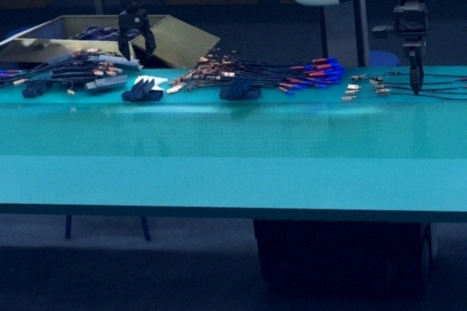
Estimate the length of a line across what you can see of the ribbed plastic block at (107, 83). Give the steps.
Actual size ~ 14.6 cm
Opposite edges: (84, 87), (127, 80)
Size in pixels = sqrt((127 - 84)**2 + (87 - 80)**2) = 44 px
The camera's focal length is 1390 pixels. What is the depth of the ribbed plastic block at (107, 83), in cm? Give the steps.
Depth = focal length * actual size / size in pixels = 1390 * 14.6 / 44 = 461.2 cm
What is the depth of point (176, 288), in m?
4.960
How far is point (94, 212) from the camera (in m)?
3.806
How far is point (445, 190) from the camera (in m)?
3.666
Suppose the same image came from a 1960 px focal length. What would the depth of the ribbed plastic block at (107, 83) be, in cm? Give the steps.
Depth = focal length * actual size / size in pixels = 1960 * 14.6 / 44 = 650.4 cm
